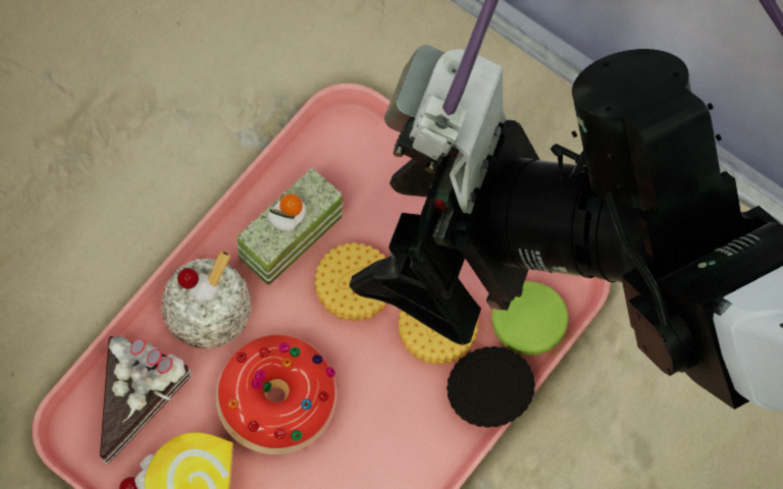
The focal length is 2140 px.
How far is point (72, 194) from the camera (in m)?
1.295
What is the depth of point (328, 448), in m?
1.237
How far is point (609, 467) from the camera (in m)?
1.247
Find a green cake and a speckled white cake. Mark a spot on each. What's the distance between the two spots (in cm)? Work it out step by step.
Green cake: pixel (306, 208), depth: about 126.2 cm
Speckled white cake: pixel (218, 317), depth: about 123.6 cm
Difference across the image: about 8.1 cm
Depth difference = 126.2 - 123.6 = 2.6 cm
Distance = sqrt(difference across the image^2 + depth difference^2) = sqrt(8.1^2 + 2.6^2) = 8.5 cm
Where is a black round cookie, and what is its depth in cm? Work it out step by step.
Location: (489, 398)
Edges: (446, 387), (535, 387)
Size in the image = 535 - 446 = 89 px
Physical size: about 5.2 cm
Depth = focal length * physical size / size in the image = 2140 * 5.2 / 89 = 125.0 cm
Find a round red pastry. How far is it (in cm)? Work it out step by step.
Location: (235, 396)
Edges: (216, 394), (336, 394)
Size in the image = 336 - 216 = 120 px
Physical size: about 6.9 cm
Depth = focal length * physical size / size in the image = 2140 * 6.9 / 120 = 123.0 cm
